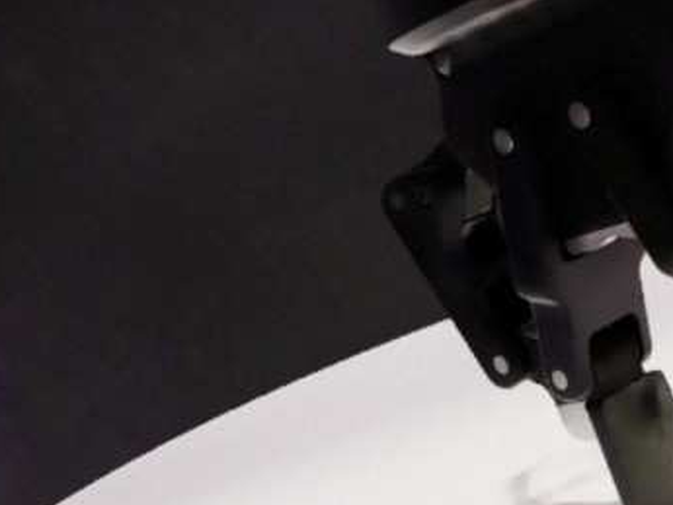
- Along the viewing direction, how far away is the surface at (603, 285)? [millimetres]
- Roughly 334 mm
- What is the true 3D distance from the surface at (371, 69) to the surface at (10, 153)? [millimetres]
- Roughly 586 mm
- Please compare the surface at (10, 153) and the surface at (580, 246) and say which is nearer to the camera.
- The surface at (580, 246)
